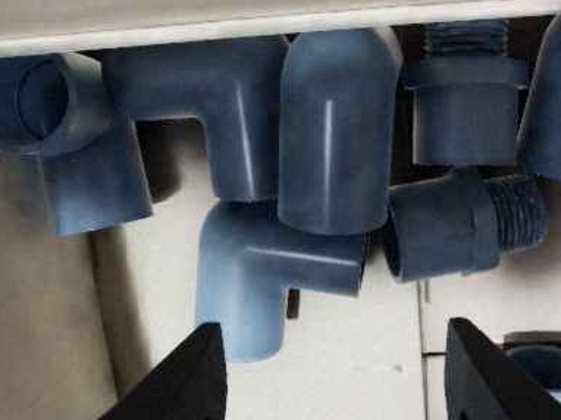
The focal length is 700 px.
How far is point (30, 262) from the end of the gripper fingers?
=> Approximately 0.107 m.
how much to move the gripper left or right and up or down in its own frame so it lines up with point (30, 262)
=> 0.080 m left and 0.027 m down.
